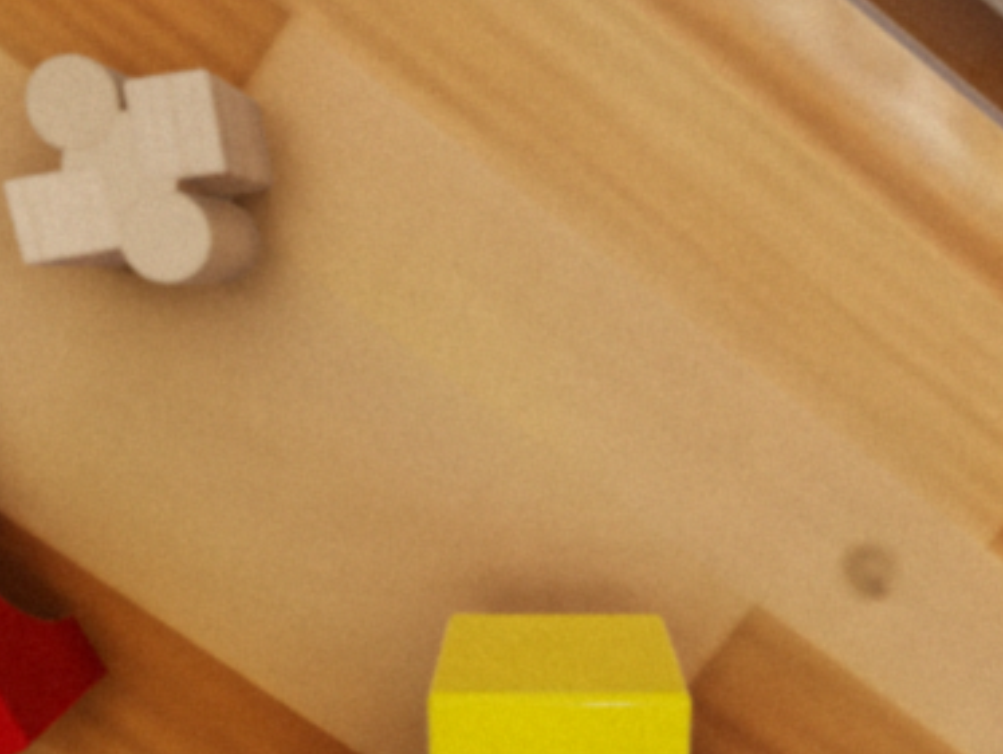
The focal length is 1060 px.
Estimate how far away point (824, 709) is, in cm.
17.8
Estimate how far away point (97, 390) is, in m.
0.17
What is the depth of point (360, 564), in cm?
17.3
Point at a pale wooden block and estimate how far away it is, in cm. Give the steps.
Position in the image: (191, 135)
Edges: (127, 262), (153, 75)
Apparent size = √((153 - 127)² + (262 - 75)²) = 189 px
True size ≈ 2.3 cm
Distance from the camera = focal length · true size / apparent size = 1060 · 2.3 / 189 = 12.9 cm
